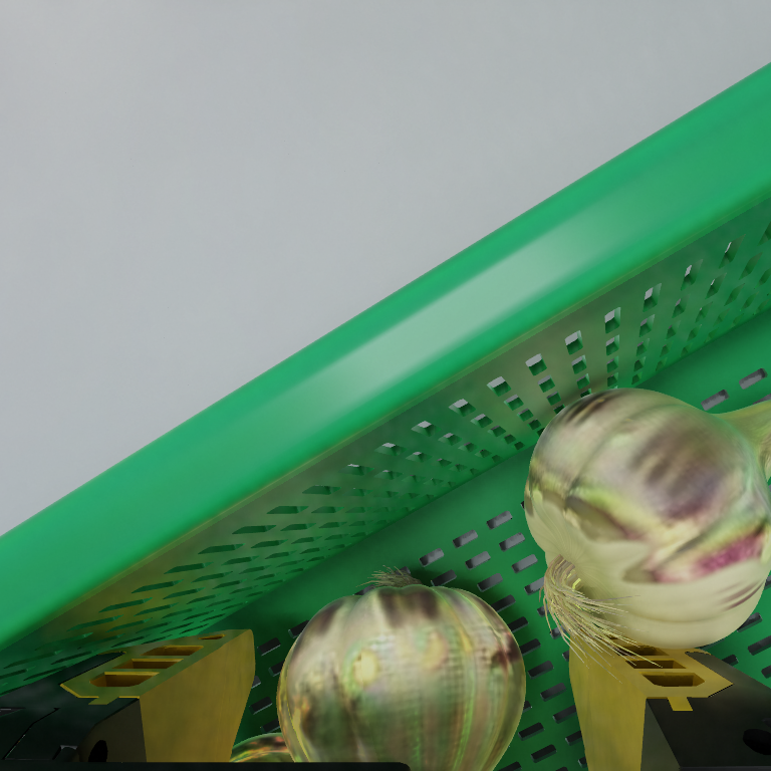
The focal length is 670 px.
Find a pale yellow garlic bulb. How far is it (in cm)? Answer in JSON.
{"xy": [415, 685], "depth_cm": 14.6}
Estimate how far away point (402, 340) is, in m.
0.096
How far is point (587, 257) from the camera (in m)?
0.093
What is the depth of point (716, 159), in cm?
9.1
